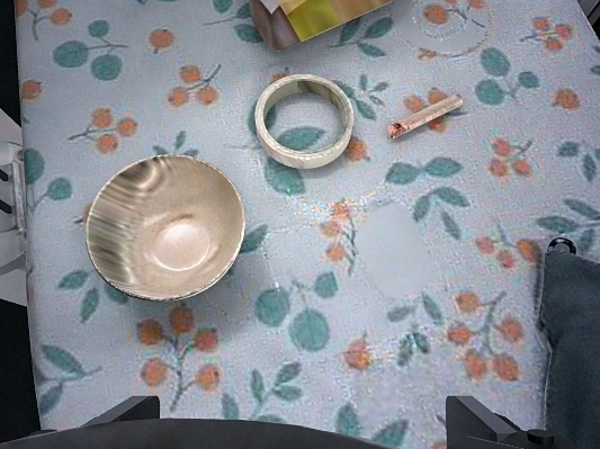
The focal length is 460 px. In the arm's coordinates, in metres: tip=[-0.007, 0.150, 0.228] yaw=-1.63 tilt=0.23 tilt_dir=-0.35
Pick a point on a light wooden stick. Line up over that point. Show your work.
Light wooden stick: pixel (412, 120)
Where the gripper would land: (297, 402)
Gap right in the picture ≈ 0.107 m
Gap up in the picture ≈ 0.254 m
Picture right, in the arm's axes = (cos(yaw), sin(yaw)) = (cos(-1.63), sin(-1.63)) = (-0.059, -0.998)
Picture up, in the arm's axes = (-sin(yaw), cos(yaw)) = (0.998, -0.059)
Move = gap right × picture right + gap up × picture up = 0.107 × (-0.059, -0.998) + 0.254 × (0.998, -0.059) = (0.247, -0.122) m
New position = tip + move = (-0.007, 0.150) + (0.247, -0.122) = (0.240, 0.028) m
Distance to move = √(0.247² + (-0.122)²) = 0.275 m
Already lined up (within 0.02 m)? 0.275 ≥ 0.02, so no
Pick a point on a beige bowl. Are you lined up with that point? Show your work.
Beige bowl: pixel (189, 217)
Where the gripper would land: (297, 402)
Gap right in the picture ≈ -0.097 m
Gap up in the picture ≈ 0.152 m
Picture right, in the arm's axes = (cos(yaw), sin(yaw)) = (cos(-1.63), sin(-1.63)) = (-0.059, -0.998)
Picture up, in the arm's axes = (-sin(yaw), cos(yaw)) = (0.998, -0.059)
Move = gap right × picture right + gap up × picture up = -0.097 × (-0.059, -0.998) + 0.152 × (0.998, -0.059) = (0.157, 0.088) m
New position = tip + move = (-0.007, 0.150) + (0.157, 0.088) = (0.150, 0.238) m
Distance to move = √(0.157² + 0.088²) = 0.180 m
Lined up (within 0.02 m)? 0.180 ≥ 0.02, so no
